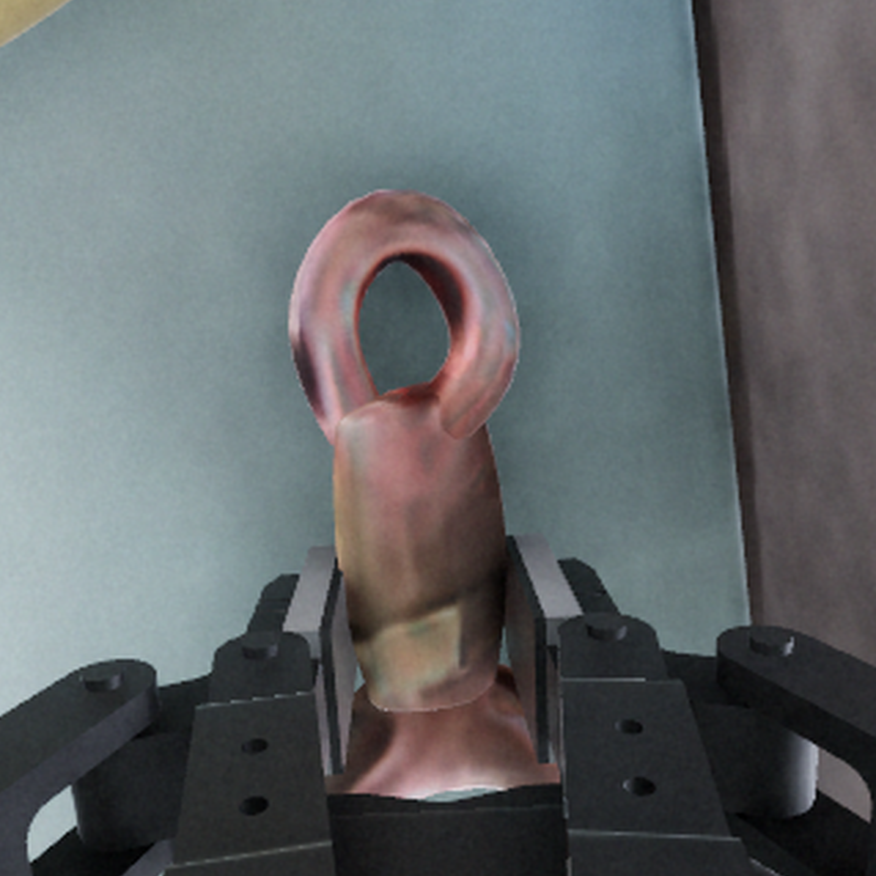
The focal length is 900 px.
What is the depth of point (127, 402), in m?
0.17
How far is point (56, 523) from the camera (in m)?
0.18
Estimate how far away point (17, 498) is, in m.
0.18
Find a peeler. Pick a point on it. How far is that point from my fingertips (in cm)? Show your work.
Where the fingertips would meet: at (429, 608), depth: about 15.2 cm
Peeler: at (399, 512), depth: about 13.7 cm
Forward = object depth - fingertip depth = 13.7 - 15.2 = -1.5 cm
Right of the fingertips: about -0.5 cm
Down from the fingertips: about -1.7 cm
Distance = sqrt(forward^2 + right^2 + down^2) = sqrt((-1.5)^2 + (-0.5)^2 + (-1.7)^2) = 2.3 cm
